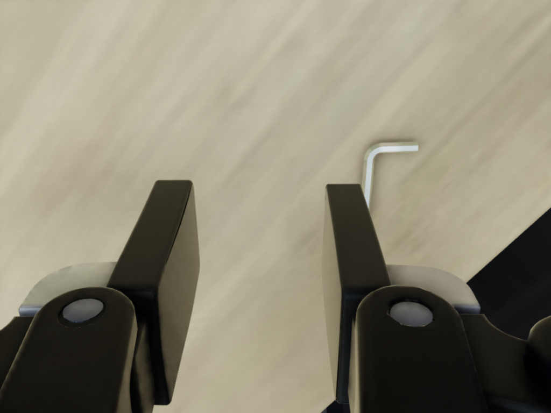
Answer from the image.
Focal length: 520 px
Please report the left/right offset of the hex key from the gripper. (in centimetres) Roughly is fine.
right 4
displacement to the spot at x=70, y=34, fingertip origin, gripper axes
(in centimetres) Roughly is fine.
left 6 / up 3 / forward 7
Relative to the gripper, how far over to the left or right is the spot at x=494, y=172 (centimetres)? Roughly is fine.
right 8
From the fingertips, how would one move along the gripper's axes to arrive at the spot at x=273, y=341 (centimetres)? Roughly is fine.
right 0 / down 8 / forward 6
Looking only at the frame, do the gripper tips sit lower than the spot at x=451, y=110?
yes
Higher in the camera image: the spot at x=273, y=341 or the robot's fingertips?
the robot's fingertips
